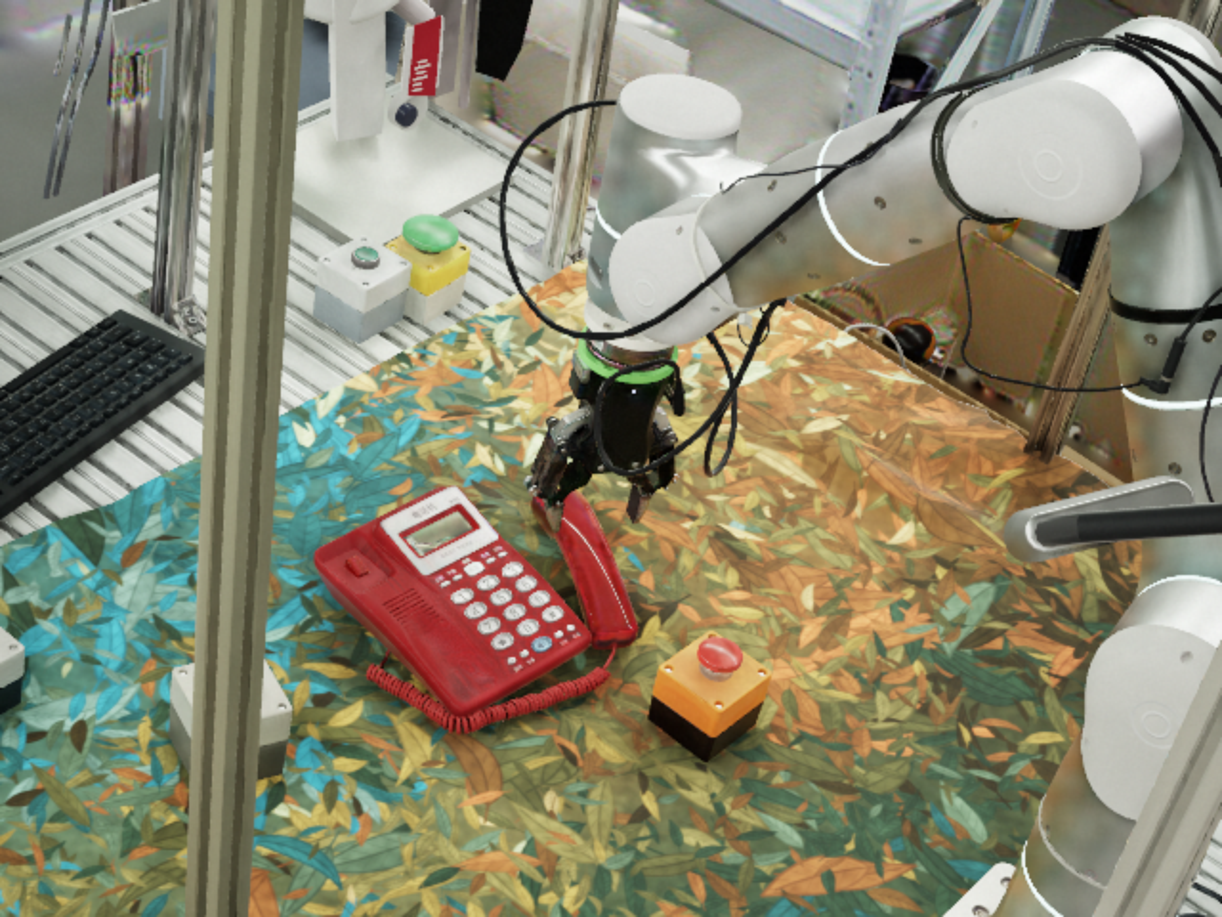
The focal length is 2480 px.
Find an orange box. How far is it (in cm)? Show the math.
Position in the image: (715, 709)
Edge pixels: (674, 738), (742, 651)
Apparent size = sqrt((742 - 674)^2 + (738 - 651)^2) = 110 px
Actual size: about 9.9 cm
Depth = focal length * actual size / apparent size = 2480 * 9.9 / 110 = 223.2 cm
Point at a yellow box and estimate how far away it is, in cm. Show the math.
Position in the image: (428, 300)
Edge pixels: (419, 214), (444, 311)
Apparent size = sqrt((444 - 419)^2 + (311 - 214)^2) = 100 px
Actual size: about 10.6 cm
Depth = focal length * actual size / apparent size = 2480 * 10.6 / 100 = 262.9 cm
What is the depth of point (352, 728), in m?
2.088
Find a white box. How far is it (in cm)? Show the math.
Position in the image: (346, 287)
Edge pixels: (316, 262), (402, 314)
Apparent size = sqrt((402 - 316)^2 + (314 - 262)^2) = 100 px
Actual size: about 10.8 cm
Depth = focal length * actual size / apparent size = 2480 * 10.8 / 100 = 267.8 cm
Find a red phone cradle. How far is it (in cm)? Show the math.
Position in the image: (388, 568)
Edge pixels: (373, 519), (529, 683)
Apparent size = sqrt((529 - 373)^2 + (683 - 519)^2) = 226 px
Actual size: about 20.8 cm
Depth = focal length * actual size / apparent size = 2480 * 20.8 / 226 = 228.2 cm
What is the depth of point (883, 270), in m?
3.582
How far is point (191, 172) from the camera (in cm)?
238.8
